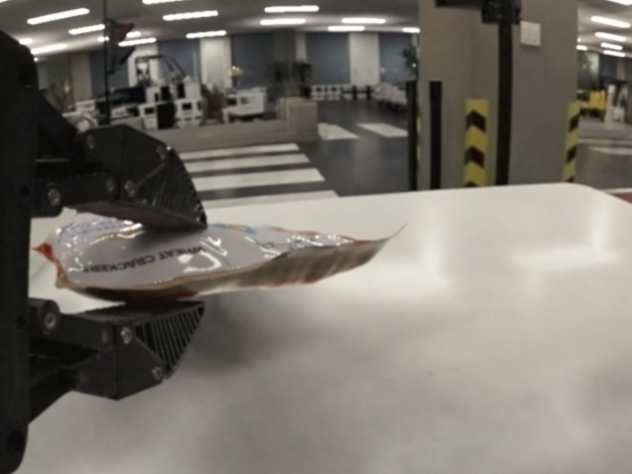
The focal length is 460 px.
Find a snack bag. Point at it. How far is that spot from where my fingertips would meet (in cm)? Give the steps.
Where the fingertips would meet: pixel (179, 264), depth ≈ 19.6 cm
Snack bag: pixel (108, 260), depth ≈ 15.6 cm
Forward = object depth - fingertip depth = 15.6 - 19.6 = -4.0 cm
Right of the fingertips ≈ -1.5 cm
Down from the fingertips ≈ -0.4 cm
Total distance = sqrt(forward^2 + right^2 + down^2) = sqrt((-4.0)^2 + (-1.5)^2 + (-0.4)^2) = 4.3 cm
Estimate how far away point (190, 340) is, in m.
0.18
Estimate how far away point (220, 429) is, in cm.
21.0
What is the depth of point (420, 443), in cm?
19.8
